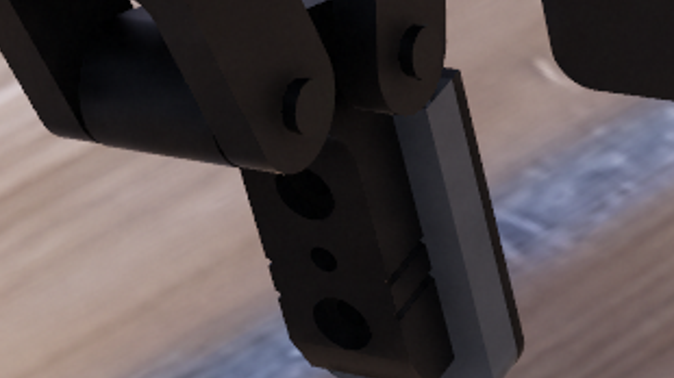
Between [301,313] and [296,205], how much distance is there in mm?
13

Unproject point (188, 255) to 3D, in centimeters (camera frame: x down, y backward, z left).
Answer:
(1.0, -45.9, 2.3)

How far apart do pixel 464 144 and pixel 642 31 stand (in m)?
0.06

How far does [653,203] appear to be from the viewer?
1.461 feet

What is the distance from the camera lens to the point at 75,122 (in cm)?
26.5

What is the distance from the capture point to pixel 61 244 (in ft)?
1.54

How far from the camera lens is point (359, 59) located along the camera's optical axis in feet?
0.88

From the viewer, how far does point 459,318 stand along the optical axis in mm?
294

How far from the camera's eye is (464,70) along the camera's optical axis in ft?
1.60

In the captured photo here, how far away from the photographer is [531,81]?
48.0 cm

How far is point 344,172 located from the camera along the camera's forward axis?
27.9 cm

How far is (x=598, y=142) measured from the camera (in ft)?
1.51

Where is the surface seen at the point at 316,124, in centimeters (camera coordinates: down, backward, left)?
(-0.5, -25.8, 0.2)

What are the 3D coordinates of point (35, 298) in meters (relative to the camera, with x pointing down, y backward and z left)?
(0.017, -0.458, 0.046)
